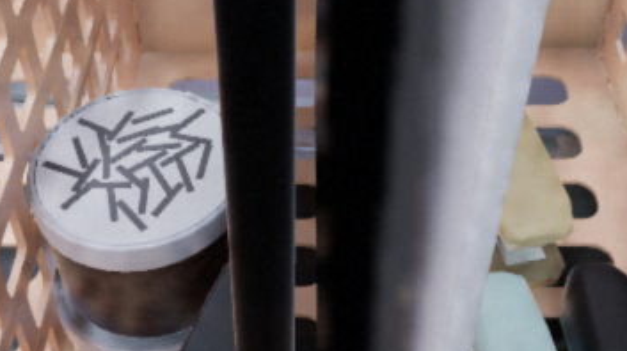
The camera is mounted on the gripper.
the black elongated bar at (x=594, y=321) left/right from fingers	right 7.2 centimetres
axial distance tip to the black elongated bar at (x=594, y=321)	7.0 centimetres
